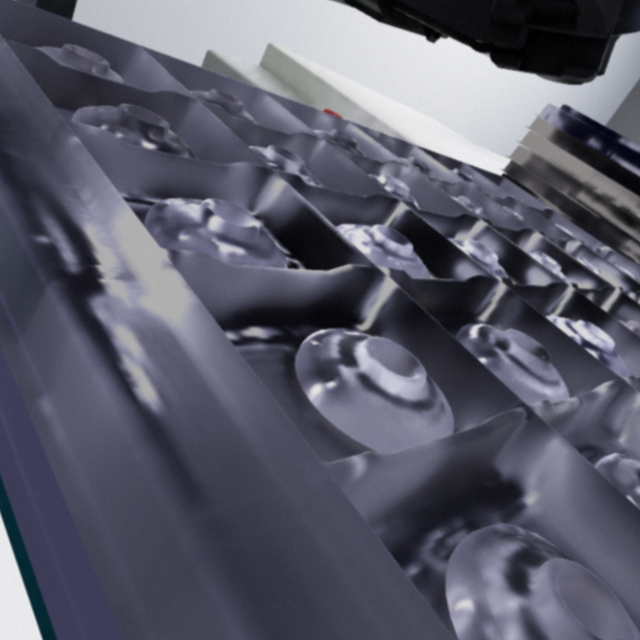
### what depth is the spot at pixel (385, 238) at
19.0 centimetres

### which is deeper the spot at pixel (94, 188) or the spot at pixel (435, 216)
The spot at pixel (435, 216)

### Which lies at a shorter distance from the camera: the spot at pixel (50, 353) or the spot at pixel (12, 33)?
The spot at pixel (50, 353)

